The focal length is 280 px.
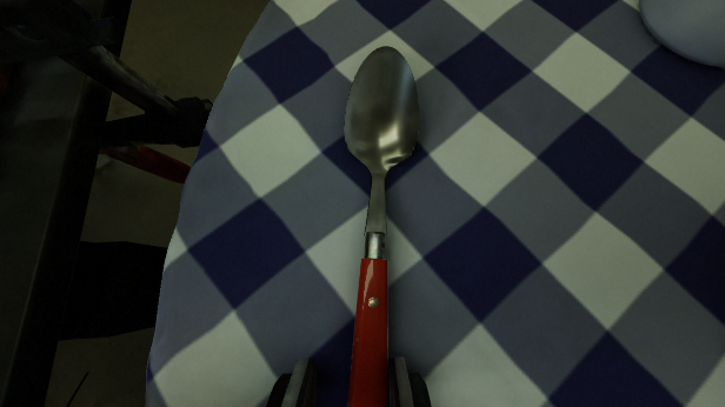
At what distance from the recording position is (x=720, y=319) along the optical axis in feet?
0.428

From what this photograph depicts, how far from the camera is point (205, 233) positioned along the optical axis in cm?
14.7

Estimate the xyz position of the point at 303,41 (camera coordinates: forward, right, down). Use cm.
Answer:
(18.0, -3.9, -10.5)

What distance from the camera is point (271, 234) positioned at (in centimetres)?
14.7

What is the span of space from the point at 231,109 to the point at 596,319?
0.738ft

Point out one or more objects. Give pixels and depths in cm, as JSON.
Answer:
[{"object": "spoon", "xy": [390, 77], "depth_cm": 14.9}]

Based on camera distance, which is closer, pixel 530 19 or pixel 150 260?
pixel 530 19

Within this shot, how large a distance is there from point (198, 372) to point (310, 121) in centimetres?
14.0

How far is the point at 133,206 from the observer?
3.082 feet

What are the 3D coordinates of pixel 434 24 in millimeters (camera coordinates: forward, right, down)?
(182, 48, -119)

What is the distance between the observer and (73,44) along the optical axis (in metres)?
0.116

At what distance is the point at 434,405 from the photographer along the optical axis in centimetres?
12.5

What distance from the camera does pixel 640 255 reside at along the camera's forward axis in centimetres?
13.9

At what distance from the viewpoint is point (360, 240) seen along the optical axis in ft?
0.476

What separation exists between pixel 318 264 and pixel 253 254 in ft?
0.113

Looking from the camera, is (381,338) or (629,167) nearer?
(381,338)

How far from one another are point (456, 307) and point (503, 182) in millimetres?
72

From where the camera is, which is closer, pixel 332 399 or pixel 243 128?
pixel 332 399
